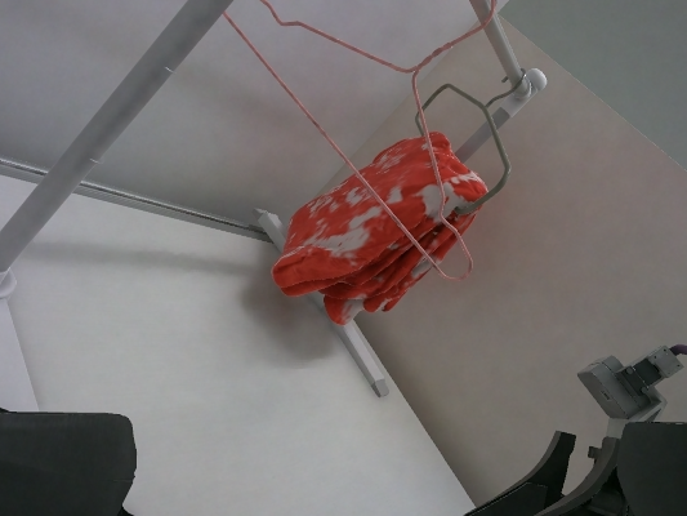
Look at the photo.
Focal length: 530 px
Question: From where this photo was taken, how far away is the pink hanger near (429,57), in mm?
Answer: 533 millimetres

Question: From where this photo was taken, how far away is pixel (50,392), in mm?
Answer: 428 millimetres

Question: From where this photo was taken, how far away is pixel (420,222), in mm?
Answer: 628 millimetres

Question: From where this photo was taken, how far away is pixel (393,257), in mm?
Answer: 643 millimetres

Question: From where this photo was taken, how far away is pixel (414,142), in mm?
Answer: 758 millimetres

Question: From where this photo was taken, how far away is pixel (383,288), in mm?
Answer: 661 millimetres

